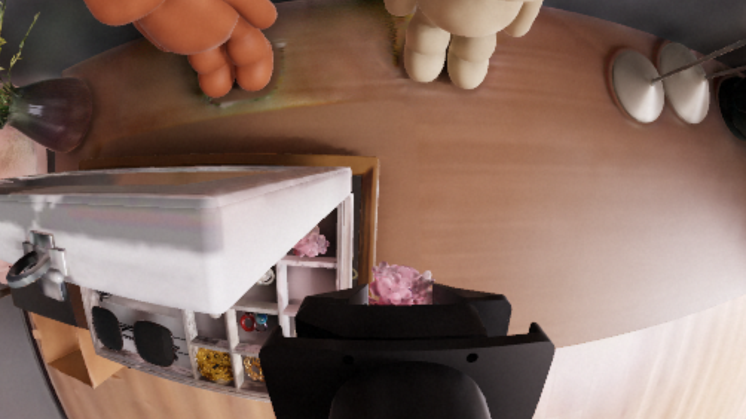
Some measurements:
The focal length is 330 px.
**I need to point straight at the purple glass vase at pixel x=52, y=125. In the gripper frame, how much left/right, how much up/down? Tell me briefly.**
It's 41.8 centimetres to the left and 14.4 centimetres up.

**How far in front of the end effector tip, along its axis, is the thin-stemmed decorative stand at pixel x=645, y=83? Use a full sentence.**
The forward distance from the fingertips along the gripper's pointing direction to the thin-stemmed decorative stand at pixel x=645, y=83 is 12.4 centimetres.

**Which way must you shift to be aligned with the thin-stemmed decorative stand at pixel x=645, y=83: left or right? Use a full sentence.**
The thin-stemmed decorative stand at pixel x=645, y=83 is positioned to the gripper's right.

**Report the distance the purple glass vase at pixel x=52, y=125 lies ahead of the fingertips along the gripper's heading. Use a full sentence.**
The axial distance from the jaws to the purple glass vase at pixel x=52, y=125 is 7.5 centimetres.

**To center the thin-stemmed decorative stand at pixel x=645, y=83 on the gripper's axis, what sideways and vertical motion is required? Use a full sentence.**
The gripper should go 29.1 centimetres to the right and 17.6 centimetres up.

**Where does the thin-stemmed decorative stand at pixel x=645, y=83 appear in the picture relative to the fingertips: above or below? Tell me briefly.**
In the picture, the thin-stemmed decorative stand at pixel x=645, y=83 is above the fingertips.

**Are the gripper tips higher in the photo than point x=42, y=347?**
Yes.

